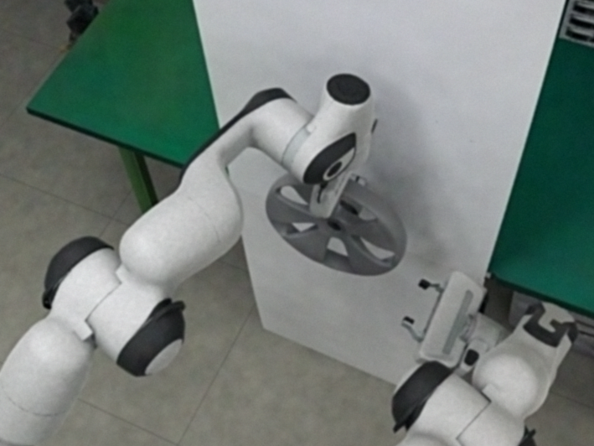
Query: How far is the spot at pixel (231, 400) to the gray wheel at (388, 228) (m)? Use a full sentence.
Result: The spot at pixel (231, 400) and the gray wheel at (388, 228) are 1.18 m apart.
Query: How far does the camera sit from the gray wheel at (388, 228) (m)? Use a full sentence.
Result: The z-distance from the camera to the gray wheel at (388, 228) is 1.58 m.
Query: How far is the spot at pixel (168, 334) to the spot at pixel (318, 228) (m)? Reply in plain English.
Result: Straight-line distance, the spot at pixel (168, 334) to the spot at pixel (318, 228): 0.63 m.
